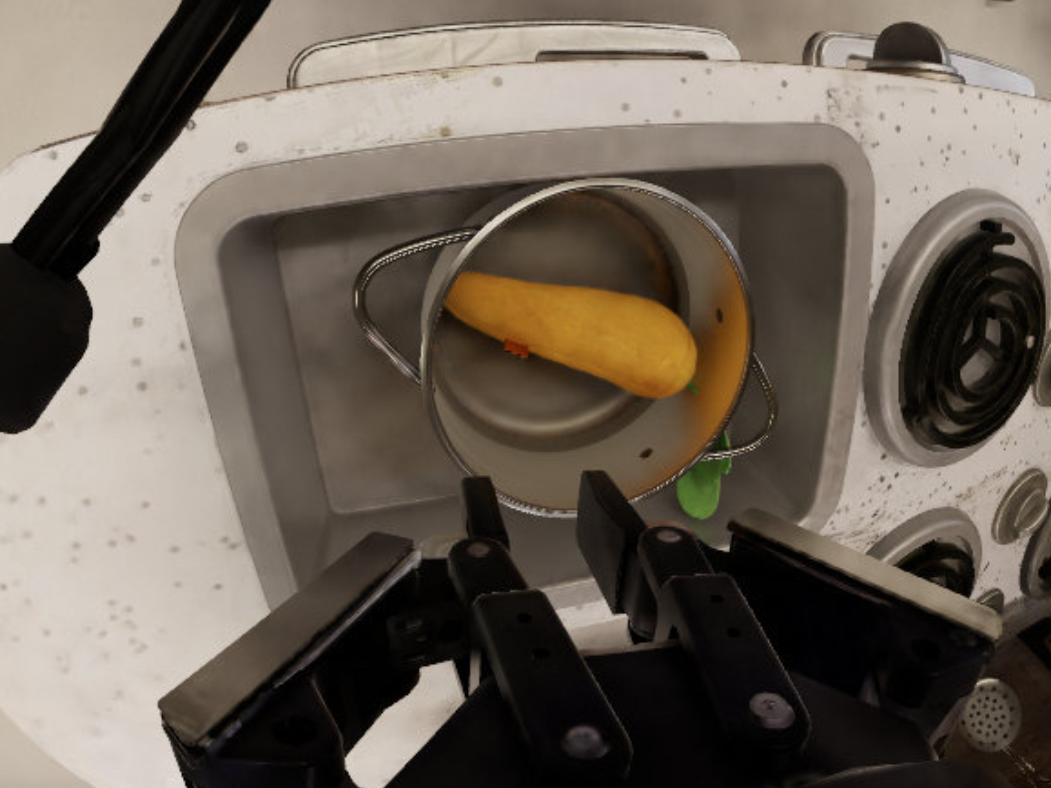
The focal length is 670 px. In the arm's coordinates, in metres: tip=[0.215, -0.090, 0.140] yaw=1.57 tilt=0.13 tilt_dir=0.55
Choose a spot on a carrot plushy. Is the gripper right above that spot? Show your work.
Carrot plushy: pixel (583, 327)
Where the gripper would land: (462, 350)
Offset right in the image ≈ 0.042 m
Offset up in the image ≈ 0.020 m
Image right, in the arm's axes = (cos(yaw), sin(yaw)) = (cos(1.57), sin(1.57)) = (0.001, 1.000)
Image up, in the arm's axes = (-sin(yaw), cos(yaw)) = (-1.000, 0.001)
Move = offset right × image right + offset up × image up = 0.042 × (0.001, 1.000) + 0.020 × (-1.000, 0.001) = (-0.020, 0.042) m
New position = tip + move = (0.215, -0.090) + (-0.020, 0.042) = (0.195, -0.048) m
Distance to move = √((-0.020)² + 0.042²) = 0.047 m
Lined up (within 0.02 m)? 0.047 ≥ 0.02, so no
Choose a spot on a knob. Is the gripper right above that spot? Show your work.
Knob: pixel (904, 37)
Where the gripper would land: (462, 350)
Offset right in the image ≈ 0.218 m
Offset up in the image ≈ 0.162 m
Image right, in the arm's axes = (cos(yaw), sin(yaw)) = (cos(1.57), sin(1.57)) = (0.001, 1.000)
Image up, in the arm's axes = (-sin(yaw), cos(yaw)) = (-1.000, 0.001)
Move = offset right × image right + offset up × image up = 0.218 × (0.001, 1.000) + 0.162 × (-1.000, 0.001) = (-0.162, 0.218) m
New position = tip + move = (0.215, -0.090) + (-0.162, 0.218) = (0.053, 0.128) m
Distance to move = √((-0.162)² + 0.218²) = 0.272 m
Lined up (within 0.02 m)? 0.272 ≥ 0.02, so no
